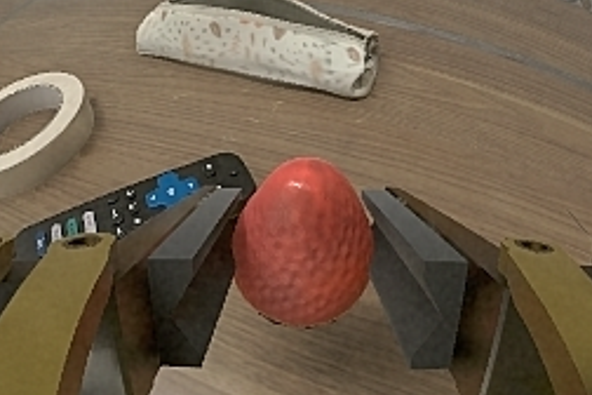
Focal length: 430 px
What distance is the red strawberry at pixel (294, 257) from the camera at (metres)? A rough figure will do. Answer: Approximately 0.10 m
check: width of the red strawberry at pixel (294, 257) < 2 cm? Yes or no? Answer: No
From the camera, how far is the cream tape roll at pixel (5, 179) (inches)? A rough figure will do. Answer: Approximately 9 in
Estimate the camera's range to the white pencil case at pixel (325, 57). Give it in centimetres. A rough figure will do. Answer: Approximately 28 cm
